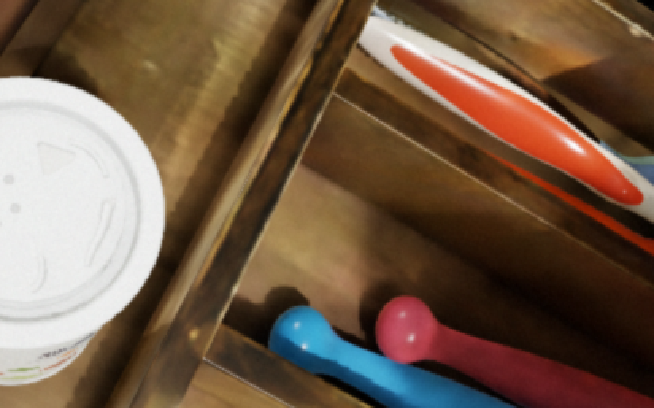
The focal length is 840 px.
Query: camera to the point at 297,8 distance pls
a) 78 mm b) 252 mm c) 453 mm d) 140 mm
Result: b)
Query: camera to the white cylindrical container @ 10,248 distance pls
a) 252 mm b) 121 mm c) 58 mm d) 524 mm
Result: b)
Query: camera to the blue knife @ 388,383 distance pls
a) 218 mm b) 459 mm c) 666 mm d) 316 mm
Result: a)
Query: camera to the point at 615,318 distance pls
a) 122 mm b) 31 mm c) 244 mm d) 61 mm
Result: c)
Query: camera to the point at 392,76 distance pls
a) 493 mm b) 942 mm c) 258 mm d) 1800 mm
Result: c)
Query: camera to the point at 162,83 distance pls
a) 230 mm b) 134 mm c) 78 mm
Result: a)
Query: Give the depth of the point at 119,94 relative to the camera.
a) 1034 mm b) 2220 mm c) 481 mm d) 224 mm
Result: d)
Query: how far away is the point at 575,259 from the camera in this shot
a) 381 mm b) 223 mm
Result: b)
